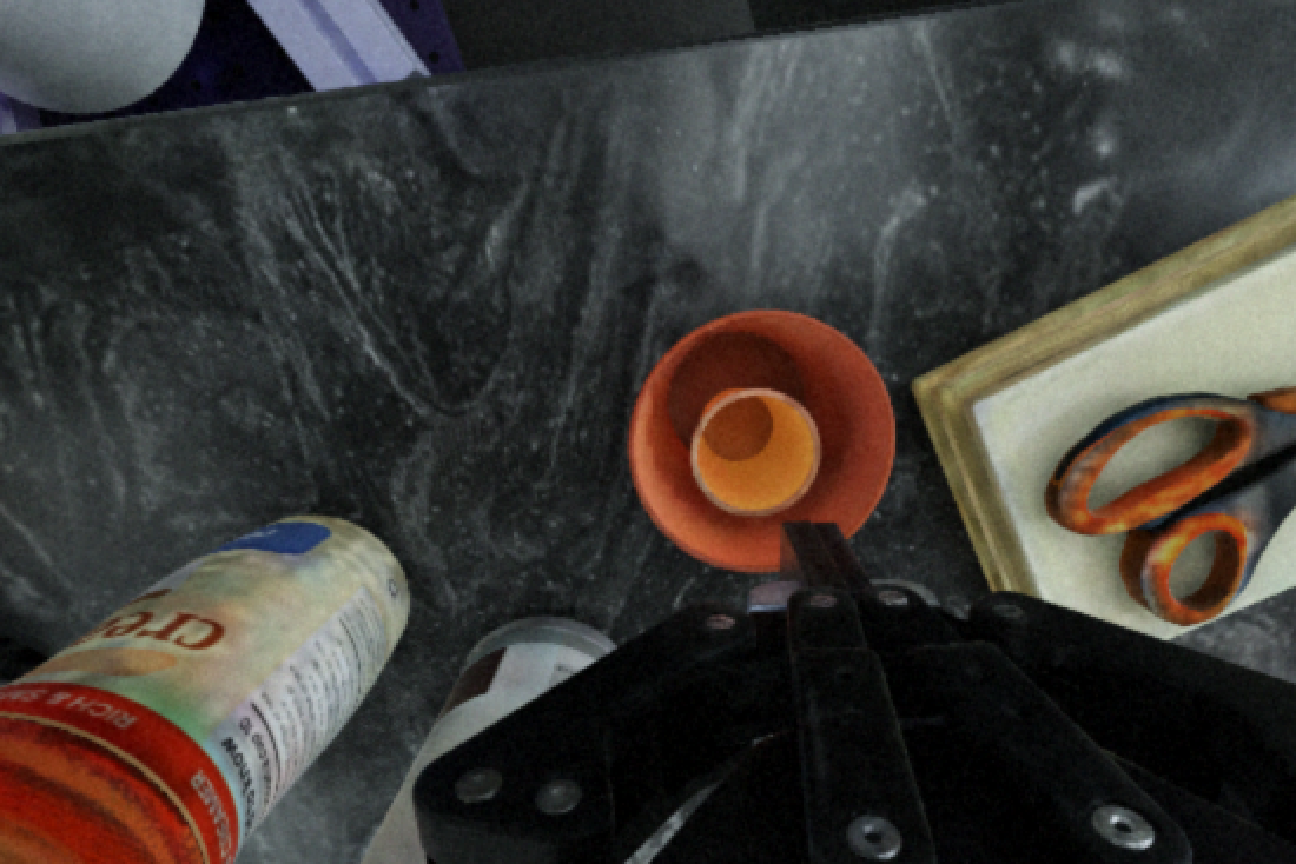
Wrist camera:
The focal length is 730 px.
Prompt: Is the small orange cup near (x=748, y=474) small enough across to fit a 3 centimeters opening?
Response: No

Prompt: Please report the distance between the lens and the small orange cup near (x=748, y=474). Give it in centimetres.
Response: Approximately 26.9 centimeters.

